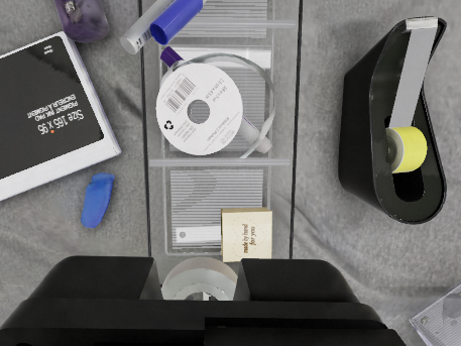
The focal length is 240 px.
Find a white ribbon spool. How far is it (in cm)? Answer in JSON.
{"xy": [176, 129], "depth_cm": 22.9}
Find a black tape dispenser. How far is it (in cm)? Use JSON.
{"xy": [390, 98], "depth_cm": 21.1}
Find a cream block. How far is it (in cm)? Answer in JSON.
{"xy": [241, 235], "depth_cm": 24.0}
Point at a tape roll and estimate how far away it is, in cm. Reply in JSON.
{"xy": [406, 158], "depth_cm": 19.8}
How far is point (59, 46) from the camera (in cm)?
22.3
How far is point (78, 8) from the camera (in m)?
0.198
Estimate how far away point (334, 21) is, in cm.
24.2
